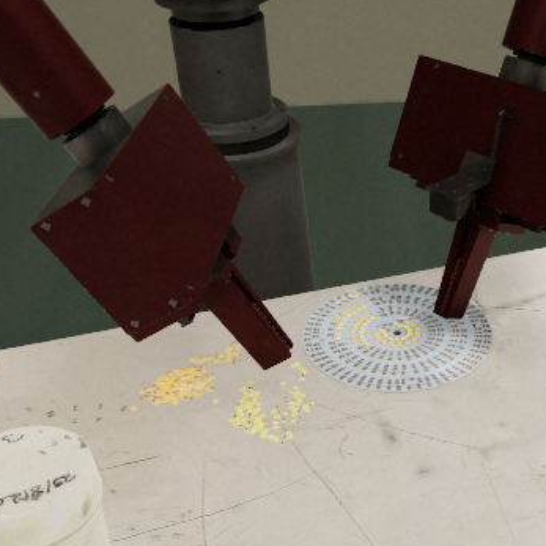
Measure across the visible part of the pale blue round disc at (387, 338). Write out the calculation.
Actual size ≈ 13.9 cm
Opposite edges: (302, 338), (492, 338)
Size in pixels = 492 − 302 = 190 px
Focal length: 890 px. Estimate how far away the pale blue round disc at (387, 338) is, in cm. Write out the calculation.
Distance = focal length × actual size ÷ size in pixels = 890 × 13.9 ÷ 190 = 65.1 cm
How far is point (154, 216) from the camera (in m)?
0.480
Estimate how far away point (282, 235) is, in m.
1.044
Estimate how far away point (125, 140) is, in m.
0.490
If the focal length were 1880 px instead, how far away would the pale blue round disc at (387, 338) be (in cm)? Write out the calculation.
Distance = focal length × actual size ÷ size in pixels = 1880 × 13.9 ÷ 190 = 137.5 cm
